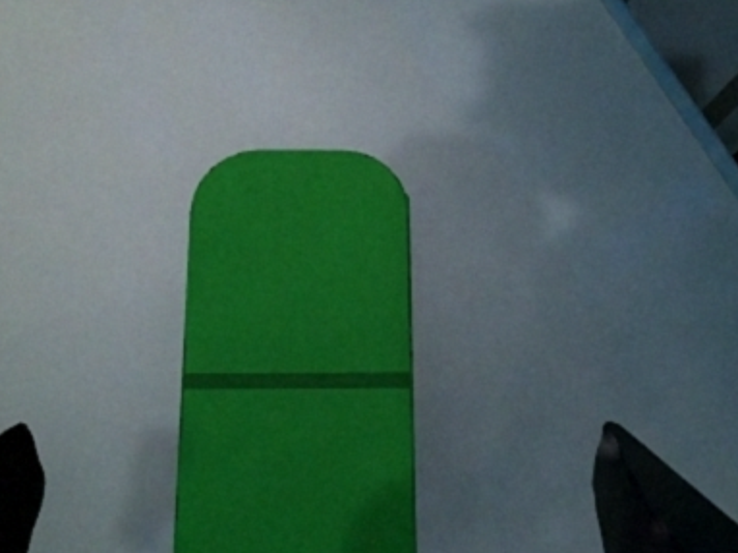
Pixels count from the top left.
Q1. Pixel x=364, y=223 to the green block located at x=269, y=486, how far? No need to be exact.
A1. 3 cm

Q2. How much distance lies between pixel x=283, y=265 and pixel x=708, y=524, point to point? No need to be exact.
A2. 5 cm

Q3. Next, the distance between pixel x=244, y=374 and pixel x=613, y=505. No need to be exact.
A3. 4 cm

